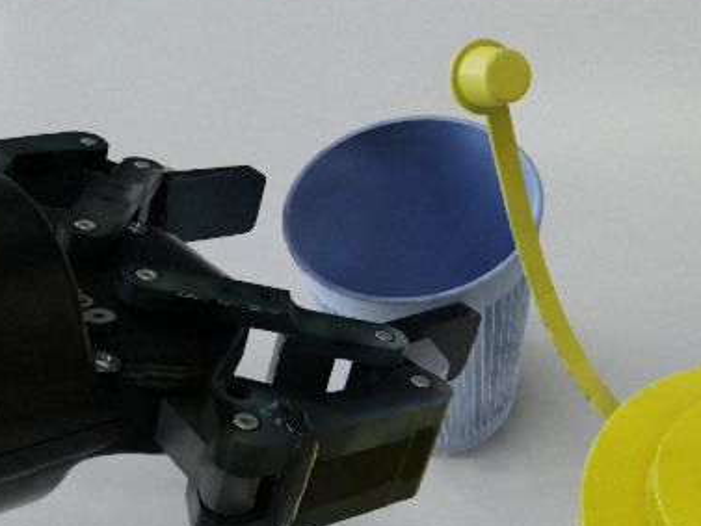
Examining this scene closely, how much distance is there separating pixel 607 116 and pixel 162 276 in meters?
0.310

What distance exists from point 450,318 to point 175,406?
0.280 feet

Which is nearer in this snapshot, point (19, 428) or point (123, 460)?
point (19, 428)

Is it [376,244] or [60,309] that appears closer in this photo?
[60,309]

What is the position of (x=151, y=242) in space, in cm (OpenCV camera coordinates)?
(-5.1, -0.5, 25.5)

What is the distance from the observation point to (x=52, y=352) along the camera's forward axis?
0.190 meters

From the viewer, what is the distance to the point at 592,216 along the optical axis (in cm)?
43.6

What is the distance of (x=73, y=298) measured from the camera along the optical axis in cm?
19.4

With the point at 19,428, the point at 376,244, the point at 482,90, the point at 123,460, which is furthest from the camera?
the point at 123,460

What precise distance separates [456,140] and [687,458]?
0.622 ft

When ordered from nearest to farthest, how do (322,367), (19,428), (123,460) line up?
(19,428) → (322,367) → (123,460)

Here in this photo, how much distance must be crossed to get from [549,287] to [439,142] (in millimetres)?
150

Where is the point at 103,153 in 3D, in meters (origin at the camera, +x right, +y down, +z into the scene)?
(-0.073, -0.033, 0.297)

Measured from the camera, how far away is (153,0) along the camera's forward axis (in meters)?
0.609

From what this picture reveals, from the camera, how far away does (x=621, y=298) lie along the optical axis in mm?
403

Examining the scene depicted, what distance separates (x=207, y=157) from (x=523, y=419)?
22.0 centimetres

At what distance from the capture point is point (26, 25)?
612 millimetres

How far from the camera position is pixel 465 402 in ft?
1.114

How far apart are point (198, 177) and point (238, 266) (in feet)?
0.489

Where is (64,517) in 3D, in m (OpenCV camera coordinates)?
(-0.108, 0.096, 0.378)

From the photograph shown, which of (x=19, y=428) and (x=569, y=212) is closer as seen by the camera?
(x=19, y=428)

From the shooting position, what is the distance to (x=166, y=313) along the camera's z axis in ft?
0.740

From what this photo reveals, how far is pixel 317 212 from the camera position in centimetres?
33.6
